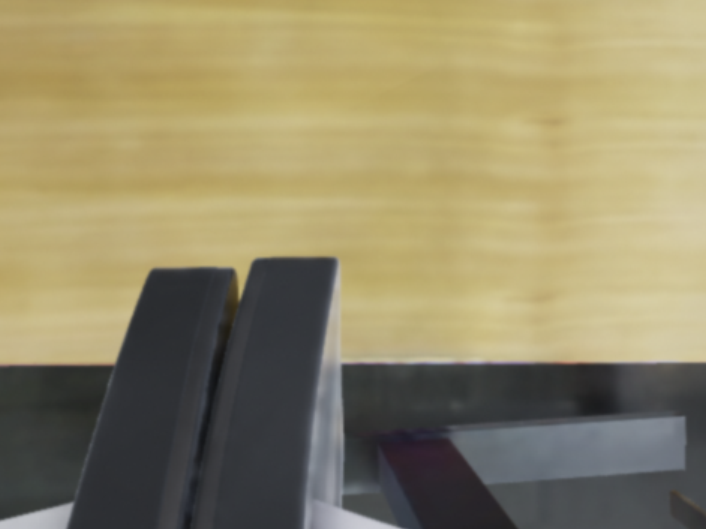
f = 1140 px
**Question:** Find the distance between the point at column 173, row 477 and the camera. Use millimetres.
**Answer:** 70 mm

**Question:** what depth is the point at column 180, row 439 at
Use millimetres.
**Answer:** 73 mm

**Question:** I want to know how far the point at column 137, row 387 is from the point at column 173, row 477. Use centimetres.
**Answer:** 1 cm

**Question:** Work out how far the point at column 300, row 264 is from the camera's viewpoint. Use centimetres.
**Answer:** 9 cm

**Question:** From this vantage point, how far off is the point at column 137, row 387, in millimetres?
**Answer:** 77 mm

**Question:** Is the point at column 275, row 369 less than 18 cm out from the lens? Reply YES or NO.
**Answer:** YES

